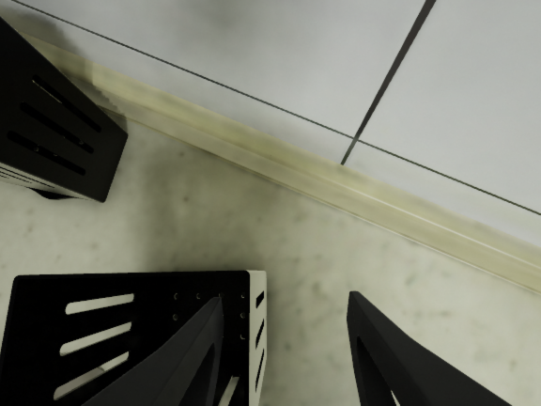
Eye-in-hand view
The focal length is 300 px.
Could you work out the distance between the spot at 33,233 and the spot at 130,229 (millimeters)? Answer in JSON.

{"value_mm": 74}

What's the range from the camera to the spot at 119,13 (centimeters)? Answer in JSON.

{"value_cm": 14.9}

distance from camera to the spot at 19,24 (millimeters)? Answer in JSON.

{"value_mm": 219}

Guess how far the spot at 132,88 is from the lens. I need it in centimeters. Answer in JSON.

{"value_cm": 21.7}

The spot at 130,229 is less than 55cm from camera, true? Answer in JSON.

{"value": true}

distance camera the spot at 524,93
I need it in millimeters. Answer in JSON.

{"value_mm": 88}

